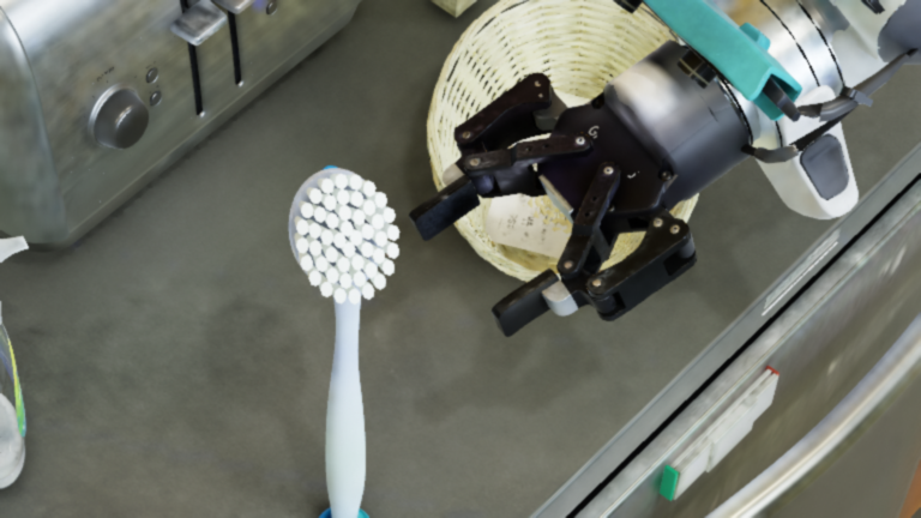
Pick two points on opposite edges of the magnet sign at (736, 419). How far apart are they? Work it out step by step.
Physical size ≈ 10.4 cm
Endpoints: (661, 493), (778, 378)
Size in pixels = √((778 − 661)² + (493 − 378)²) = 164 px
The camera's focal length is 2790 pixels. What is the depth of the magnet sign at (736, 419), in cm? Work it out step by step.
Distance = focal length × physical size ÷ size in pixels = 2790 × 10.4 ÷ 164 = 176.9 cm
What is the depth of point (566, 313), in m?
1.419
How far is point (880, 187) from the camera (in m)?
1.722
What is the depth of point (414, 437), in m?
1.578
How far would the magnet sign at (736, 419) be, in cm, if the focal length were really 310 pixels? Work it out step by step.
Distance = focal length × physical size ÷ size in pixels = 310 × 10.4 ÷ 164 = 19.7 cm
